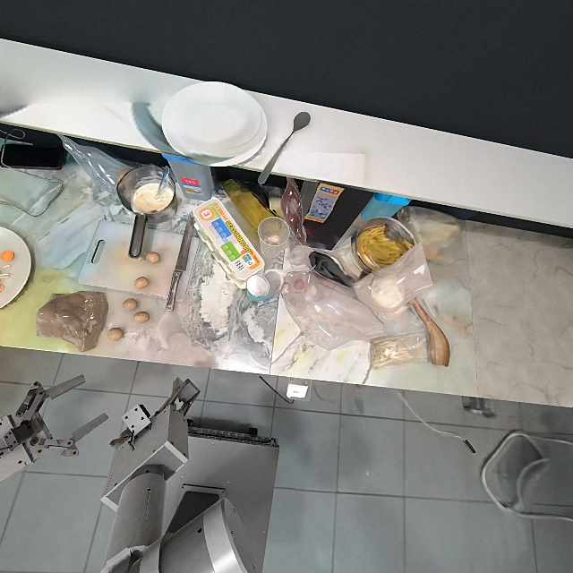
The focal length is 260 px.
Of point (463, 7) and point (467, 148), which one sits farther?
point (467, 148)

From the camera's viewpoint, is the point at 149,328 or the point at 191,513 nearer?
the point at 149,328

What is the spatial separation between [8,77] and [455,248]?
117.2cm

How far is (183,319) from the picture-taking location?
2.438 ft

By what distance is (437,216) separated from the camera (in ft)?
2.775

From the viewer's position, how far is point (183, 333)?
28.88 inches

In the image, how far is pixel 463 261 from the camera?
908 mm

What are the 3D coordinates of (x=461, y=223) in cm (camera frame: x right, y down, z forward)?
(62.9, -22.7, 94.7)

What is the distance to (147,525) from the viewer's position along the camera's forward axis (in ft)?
0.791

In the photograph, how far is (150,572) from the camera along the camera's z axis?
183 mm

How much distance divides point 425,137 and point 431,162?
6.7 cm

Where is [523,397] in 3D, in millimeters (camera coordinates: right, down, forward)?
(731, 344, 814)

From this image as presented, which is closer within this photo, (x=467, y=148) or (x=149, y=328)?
(x=467, y=148)

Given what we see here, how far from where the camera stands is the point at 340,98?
1.883 ft

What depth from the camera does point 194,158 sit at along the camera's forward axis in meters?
0.494

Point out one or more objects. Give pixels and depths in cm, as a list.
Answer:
- clear bag (105, 166): 74.4 cm
- white plate (225, 124): 53.5 cm
- white cutting board (115, 239): 76.7 cm
- saucepan (145, 190): 78.9 cm

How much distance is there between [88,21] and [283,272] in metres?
0.658

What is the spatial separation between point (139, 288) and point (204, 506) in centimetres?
83.1
